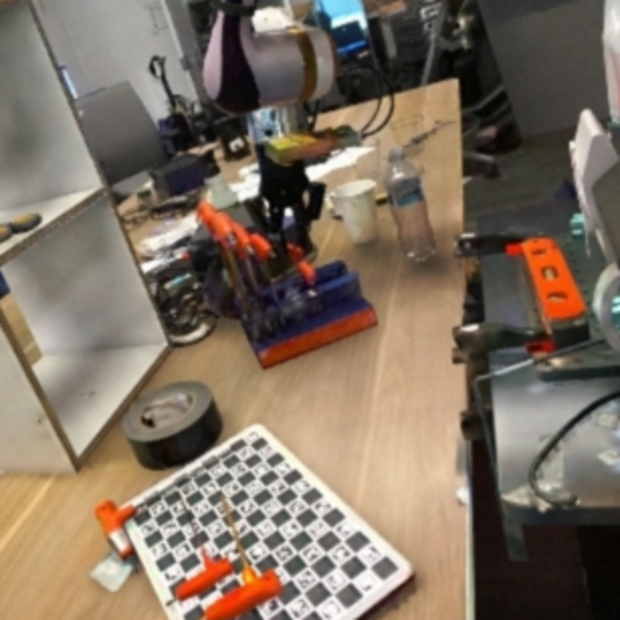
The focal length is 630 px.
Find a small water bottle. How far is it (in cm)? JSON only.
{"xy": [421, 247], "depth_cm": 110.3}
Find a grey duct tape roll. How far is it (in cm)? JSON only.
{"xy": [168, 421], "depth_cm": 89.2}
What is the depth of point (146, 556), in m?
0.66
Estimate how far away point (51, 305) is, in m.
1.16
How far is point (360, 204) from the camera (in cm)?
124.0
